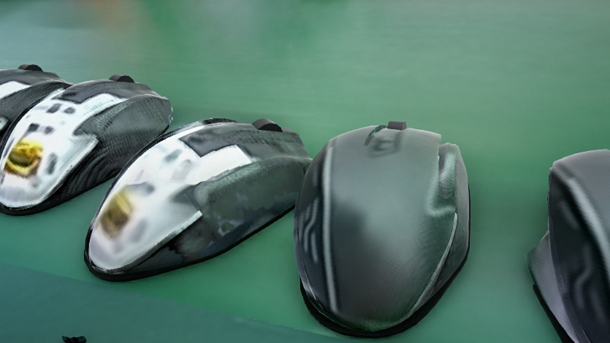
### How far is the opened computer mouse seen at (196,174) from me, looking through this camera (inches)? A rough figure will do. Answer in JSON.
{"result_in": 10}

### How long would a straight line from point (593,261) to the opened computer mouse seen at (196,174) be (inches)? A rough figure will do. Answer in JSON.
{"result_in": 6}

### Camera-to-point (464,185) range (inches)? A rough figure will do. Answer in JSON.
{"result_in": 10}

